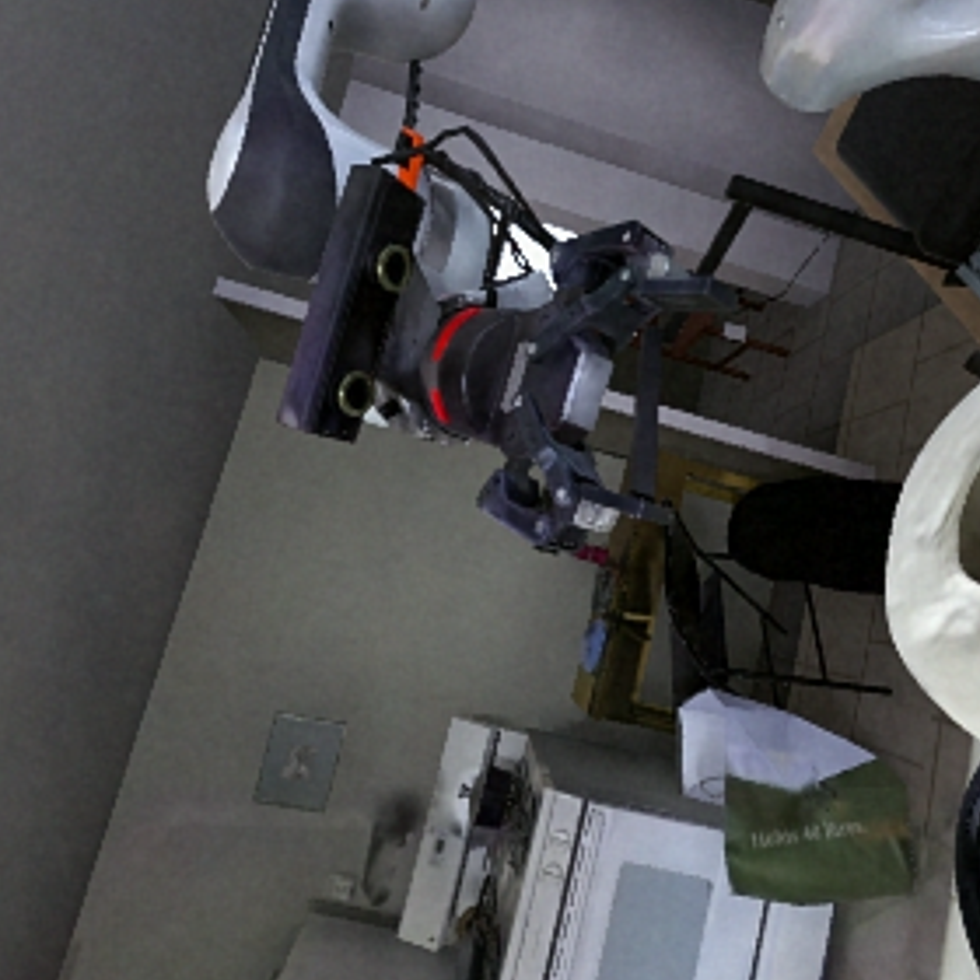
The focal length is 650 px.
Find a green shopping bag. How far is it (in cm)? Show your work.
Position in the image: (775, 803)
Edge pixels: (690, 798), (906, 798)
Span in pixels = 906 - 690 = 216 px
True span ≈ 58.7 cm
Depth = focal length · true span / span in pixels = 650 · 58.7 / 216 = 176.6 cm
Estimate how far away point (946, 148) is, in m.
0.86
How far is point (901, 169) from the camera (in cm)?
95.7
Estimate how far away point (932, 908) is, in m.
1.55
